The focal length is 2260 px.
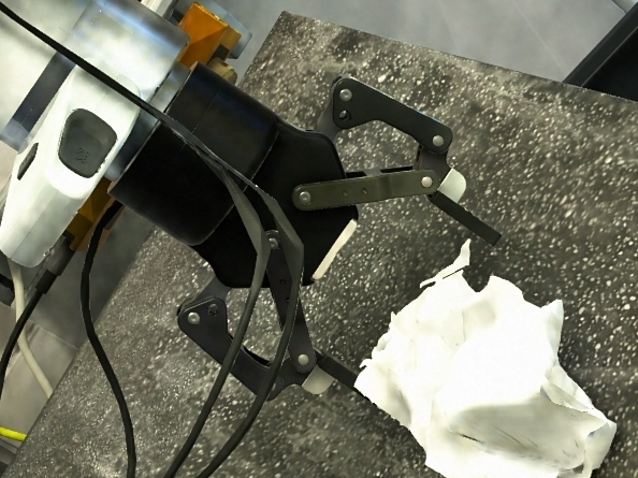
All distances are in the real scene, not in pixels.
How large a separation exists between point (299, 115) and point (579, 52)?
0.664 meters

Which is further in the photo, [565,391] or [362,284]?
[362,284]

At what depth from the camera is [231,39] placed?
1.113 meters

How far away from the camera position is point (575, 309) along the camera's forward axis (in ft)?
3.496

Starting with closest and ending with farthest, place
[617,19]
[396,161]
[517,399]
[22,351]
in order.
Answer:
[517,399], [396,161], [22,351], [617,19]

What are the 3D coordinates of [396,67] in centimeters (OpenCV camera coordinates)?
(4.4, -9.7, 126.9)

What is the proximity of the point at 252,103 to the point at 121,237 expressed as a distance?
726 millimetres

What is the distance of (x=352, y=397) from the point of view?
1.151 meters

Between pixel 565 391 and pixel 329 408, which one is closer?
pixel 565 391

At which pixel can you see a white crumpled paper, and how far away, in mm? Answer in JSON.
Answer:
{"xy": [448, 385], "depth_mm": 989}

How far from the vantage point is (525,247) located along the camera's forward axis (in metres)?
1.113

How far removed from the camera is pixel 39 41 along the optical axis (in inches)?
38.72

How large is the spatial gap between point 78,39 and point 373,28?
33.27 inches

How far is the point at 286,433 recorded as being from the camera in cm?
117.6

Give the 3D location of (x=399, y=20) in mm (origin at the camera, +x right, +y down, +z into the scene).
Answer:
(65, -176, 1826)

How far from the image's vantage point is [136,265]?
4.464ft

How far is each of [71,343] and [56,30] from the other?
30.52 inches

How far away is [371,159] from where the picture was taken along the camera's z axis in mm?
1243
